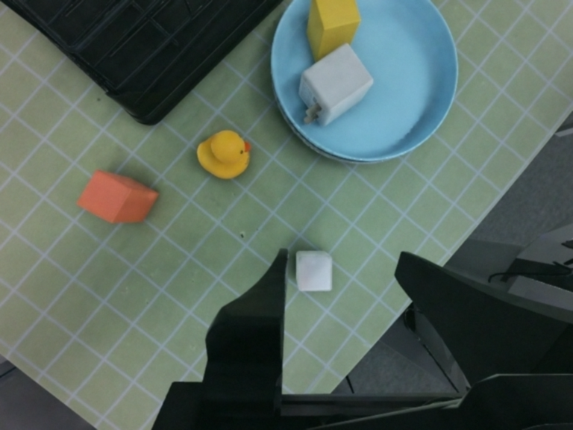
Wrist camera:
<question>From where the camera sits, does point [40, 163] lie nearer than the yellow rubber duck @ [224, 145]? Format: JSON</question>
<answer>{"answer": false}</answer>
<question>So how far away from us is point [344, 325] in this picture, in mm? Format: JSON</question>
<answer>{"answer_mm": 196}</answer>
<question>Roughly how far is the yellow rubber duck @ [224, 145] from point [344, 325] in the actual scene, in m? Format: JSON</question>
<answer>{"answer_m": 0.226}</answer>
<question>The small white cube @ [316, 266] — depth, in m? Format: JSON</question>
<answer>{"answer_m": 0.165}</answer>
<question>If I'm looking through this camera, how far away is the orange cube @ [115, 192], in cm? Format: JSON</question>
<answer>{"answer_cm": 15.2}</answer>
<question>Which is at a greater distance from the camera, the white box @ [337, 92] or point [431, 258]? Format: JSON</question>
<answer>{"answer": "point [431, 258]"}</answer>
